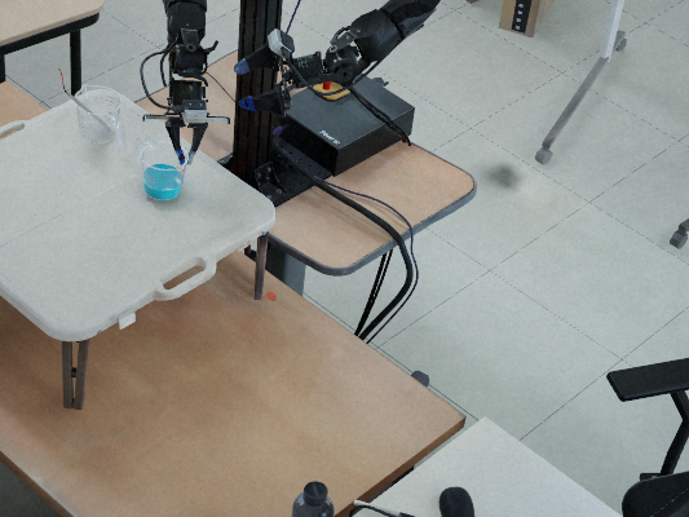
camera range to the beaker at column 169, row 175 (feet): 10.5
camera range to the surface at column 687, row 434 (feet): 11.8
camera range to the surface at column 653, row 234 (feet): 15.9
